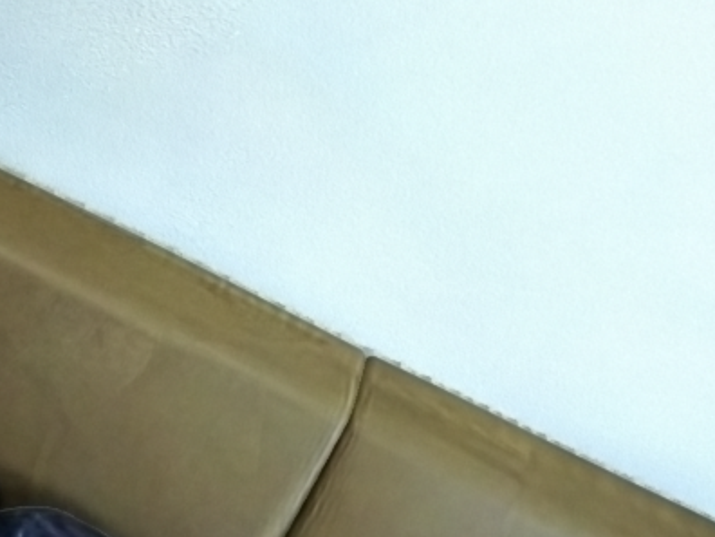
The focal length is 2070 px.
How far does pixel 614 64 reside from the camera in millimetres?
2354

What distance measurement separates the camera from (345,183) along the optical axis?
2.504 meters

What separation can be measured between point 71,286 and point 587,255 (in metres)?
0.624

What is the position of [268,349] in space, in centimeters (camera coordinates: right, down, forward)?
(-11.1, 10.0, 255.5)

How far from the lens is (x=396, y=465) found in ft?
8.380

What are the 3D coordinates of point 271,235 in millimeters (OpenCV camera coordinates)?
(-107, -40, 2567)

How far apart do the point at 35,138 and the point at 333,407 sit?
0.495m

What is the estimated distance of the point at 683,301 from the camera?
99.64 inches

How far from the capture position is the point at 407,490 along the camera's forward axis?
255.9cm

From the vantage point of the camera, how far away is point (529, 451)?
2.645 m

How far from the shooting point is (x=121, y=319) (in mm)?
2500

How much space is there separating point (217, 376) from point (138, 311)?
0.126 metres

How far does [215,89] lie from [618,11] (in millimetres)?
482

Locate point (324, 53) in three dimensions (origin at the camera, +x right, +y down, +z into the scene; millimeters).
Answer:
(-39, -250, 2402)

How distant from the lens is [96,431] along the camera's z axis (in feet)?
8.310

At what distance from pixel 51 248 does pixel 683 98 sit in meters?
0.768

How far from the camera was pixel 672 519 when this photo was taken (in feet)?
8.786

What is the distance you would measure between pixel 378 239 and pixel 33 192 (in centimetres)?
43.2
